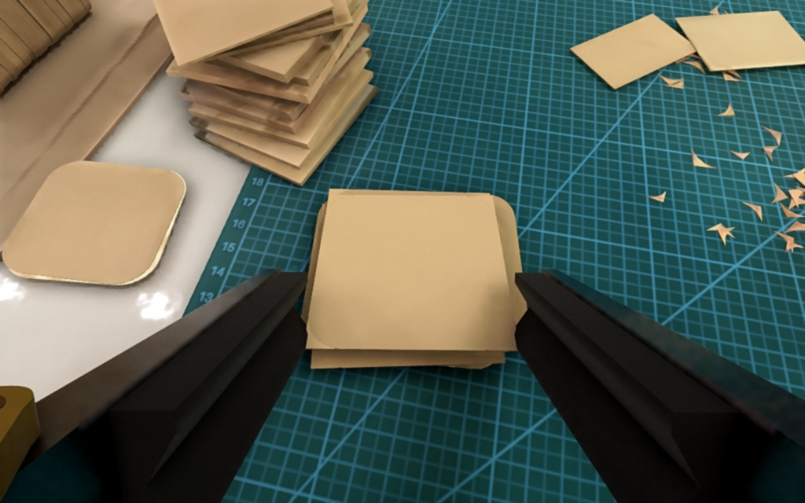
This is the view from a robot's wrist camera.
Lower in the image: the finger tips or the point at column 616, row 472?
The point at column 616, row 472 is lower in the image.
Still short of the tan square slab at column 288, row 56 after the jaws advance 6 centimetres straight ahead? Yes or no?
no
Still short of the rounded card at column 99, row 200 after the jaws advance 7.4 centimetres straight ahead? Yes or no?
no
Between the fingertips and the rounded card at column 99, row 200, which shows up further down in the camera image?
In the camera image, the fingertips appear further down.
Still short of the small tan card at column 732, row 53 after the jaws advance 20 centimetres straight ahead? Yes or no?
no
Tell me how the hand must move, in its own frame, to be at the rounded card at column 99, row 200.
The TCP reaches the rounded card at column 99, row 200 after a tool-frame translation of 12.1 centimetres to the left, 2.7 centimetres up and 4.5 centimetres forward.
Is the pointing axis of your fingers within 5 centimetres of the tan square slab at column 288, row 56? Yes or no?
no
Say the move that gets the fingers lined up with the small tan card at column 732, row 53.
15.5 centimetres to the right and 9.4 centimetres up, roughly.
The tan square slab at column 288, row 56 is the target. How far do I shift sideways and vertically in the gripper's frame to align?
The sideways and vertical offset from the gripper's axis to the tan square slab at column 288, row 56 is 4.4 centimetres to the left and 7.9 centimetres up.
